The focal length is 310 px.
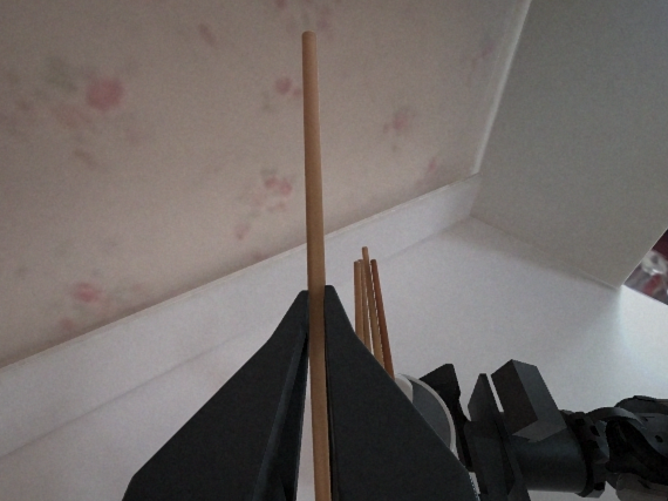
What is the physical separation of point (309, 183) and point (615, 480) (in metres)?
0.363

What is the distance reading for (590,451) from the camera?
244 mm

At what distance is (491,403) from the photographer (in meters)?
0.276

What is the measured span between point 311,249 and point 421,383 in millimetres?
224

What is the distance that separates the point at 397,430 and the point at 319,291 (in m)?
0.065

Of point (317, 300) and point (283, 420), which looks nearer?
point (283, 420)

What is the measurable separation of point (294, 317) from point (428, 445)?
5.3cm

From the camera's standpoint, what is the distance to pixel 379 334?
24.9 centimetres

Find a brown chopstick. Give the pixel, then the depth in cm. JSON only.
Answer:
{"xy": [359, 312], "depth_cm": 22.4}

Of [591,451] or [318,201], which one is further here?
[591,451]

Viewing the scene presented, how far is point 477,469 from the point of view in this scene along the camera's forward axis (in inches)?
9.74

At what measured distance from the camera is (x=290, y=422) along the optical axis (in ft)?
0.315

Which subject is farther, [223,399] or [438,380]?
[438,380]

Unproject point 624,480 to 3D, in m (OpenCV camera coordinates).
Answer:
(0.225, 0.179, 0.249)

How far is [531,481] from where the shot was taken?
249 mm

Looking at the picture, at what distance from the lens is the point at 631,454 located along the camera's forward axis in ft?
0.802

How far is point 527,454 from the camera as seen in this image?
250mm

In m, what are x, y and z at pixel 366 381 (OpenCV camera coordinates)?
(0.006, 0.027, 0.064)
